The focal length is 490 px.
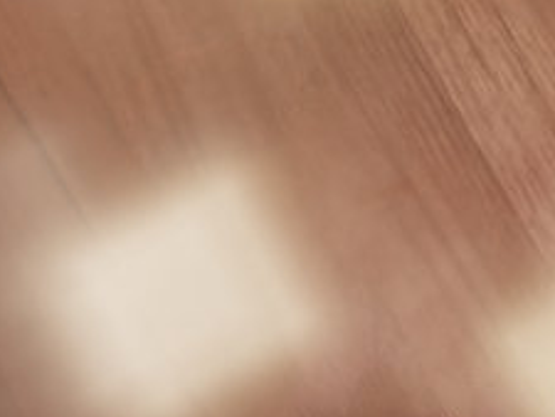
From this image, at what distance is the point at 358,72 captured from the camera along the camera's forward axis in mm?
249

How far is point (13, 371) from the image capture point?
27.9 cm

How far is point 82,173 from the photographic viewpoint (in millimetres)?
284

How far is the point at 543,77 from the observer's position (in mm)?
220

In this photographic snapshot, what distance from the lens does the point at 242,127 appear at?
26.3 centimetres

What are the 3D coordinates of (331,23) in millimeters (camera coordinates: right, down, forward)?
(33, -92, 257)

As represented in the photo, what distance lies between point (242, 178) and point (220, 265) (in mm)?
44

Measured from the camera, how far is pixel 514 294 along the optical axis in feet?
0.687

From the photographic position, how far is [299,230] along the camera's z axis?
0.246 m

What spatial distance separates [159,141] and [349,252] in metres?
0.110

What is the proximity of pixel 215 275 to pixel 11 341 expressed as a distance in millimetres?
104

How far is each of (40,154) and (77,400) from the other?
0.123 meters

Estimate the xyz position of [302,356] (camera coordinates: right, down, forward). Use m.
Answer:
(0.016, 0.072, 0.237)

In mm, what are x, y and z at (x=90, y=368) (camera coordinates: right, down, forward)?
(-82, 80, 268)

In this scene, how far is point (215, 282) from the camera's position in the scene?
0.837 feet

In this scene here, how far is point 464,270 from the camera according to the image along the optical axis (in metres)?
0.218
